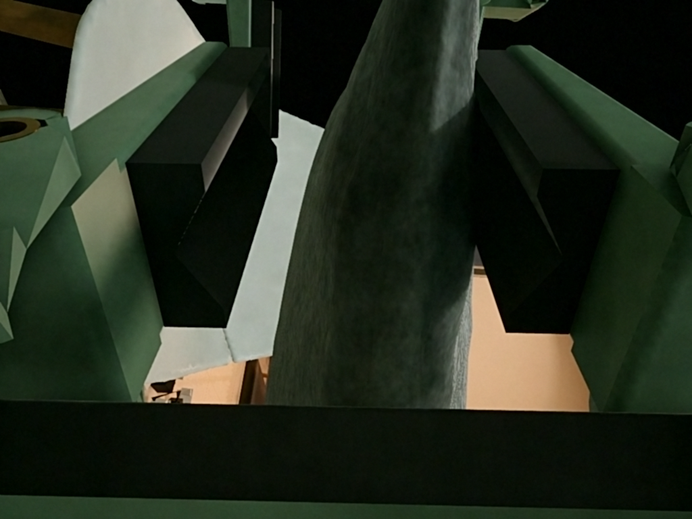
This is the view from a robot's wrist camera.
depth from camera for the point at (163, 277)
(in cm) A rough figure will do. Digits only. 6
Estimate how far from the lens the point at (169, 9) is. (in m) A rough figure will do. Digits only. 0.62
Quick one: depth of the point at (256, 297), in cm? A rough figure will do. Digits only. 89
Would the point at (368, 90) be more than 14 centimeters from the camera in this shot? No.
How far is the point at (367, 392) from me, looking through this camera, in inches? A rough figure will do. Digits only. 3
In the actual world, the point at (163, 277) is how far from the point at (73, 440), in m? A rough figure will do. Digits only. 0.04
